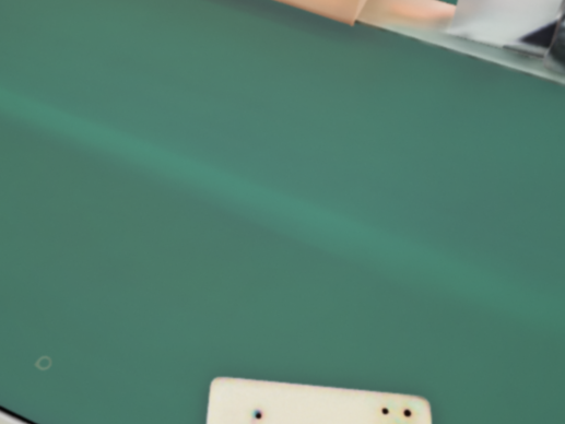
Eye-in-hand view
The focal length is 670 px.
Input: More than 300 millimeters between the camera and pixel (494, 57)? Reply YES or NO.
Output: YES.
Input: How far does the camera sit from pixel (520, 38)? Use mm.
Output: 550
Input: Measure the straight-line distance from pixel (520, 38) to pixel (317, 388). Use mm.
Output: 337
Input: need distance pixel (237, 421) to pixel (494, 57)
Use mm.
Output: 356
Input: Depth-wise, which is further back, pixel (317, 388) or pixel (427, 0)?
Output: pixel (427, 0)
